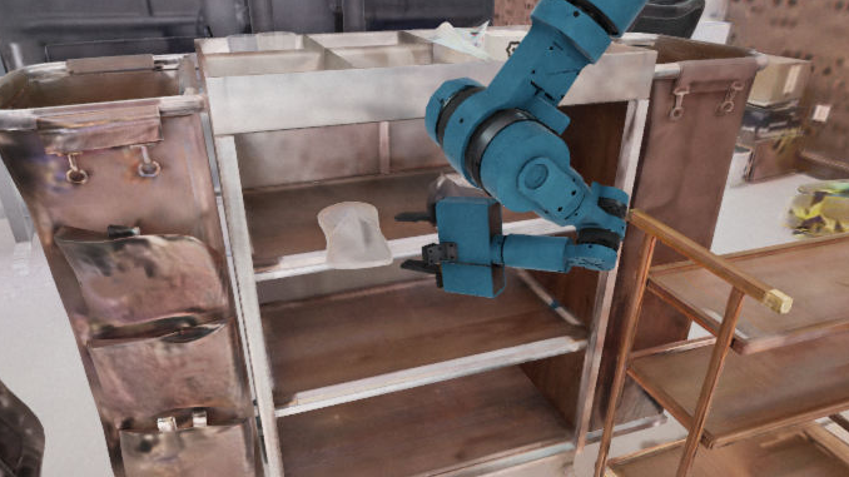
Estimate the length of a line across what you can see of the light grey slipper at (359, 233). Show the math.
Physical size ≈ 9.8 cm
Endpoints: (326, 240), (380, 230)
Size in pixels = √((380 - 326)² + (240 - 230)²) = 55 px
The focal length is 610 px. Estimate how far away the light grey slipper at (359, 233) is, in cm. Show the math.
Distance = focal length × physical size / size in pixels = 610 × 9.8 / 55 = 108.7 cm
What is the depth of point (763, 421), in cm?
120.2
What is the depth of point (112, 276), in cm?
91.6
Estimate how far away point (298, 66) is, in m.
1.100
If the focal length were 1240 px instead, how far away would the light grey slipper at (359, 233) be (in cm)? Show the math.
Distance = focal length × physical size / size in pixels = 1240 × 9.8 / 55 = 220.9 cm
